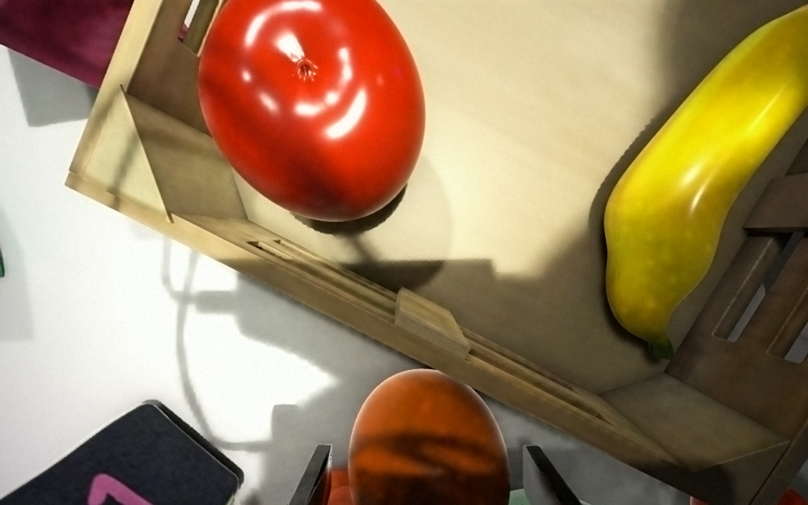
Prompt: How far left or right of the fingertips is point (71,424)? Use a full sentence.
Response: The side offset from the fingertips to point (71,424) works out to 218 millimetres to the left.

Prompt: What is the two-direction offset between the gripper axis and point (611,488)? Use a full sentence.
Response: Aiming the tool tip at point (611,488) without moving forward requires 120 millimetres to the right and 51 millimetres down.

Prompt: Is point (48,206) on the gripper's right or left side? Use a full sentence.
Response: To reach point (48,206), the hand has to go left.

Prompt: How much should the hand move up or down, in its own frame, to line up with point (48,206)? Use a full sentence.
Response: Seen from the wrist camera, point (48,206) sits off the gripper axis vertically, at 124 millimetres up.

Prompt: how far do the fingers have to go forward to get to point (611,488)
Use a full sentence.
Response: Ignoring sideways offset, point (611,488) is ahead of the fingertips along the gripper's pointing direction by 32 millimetres.

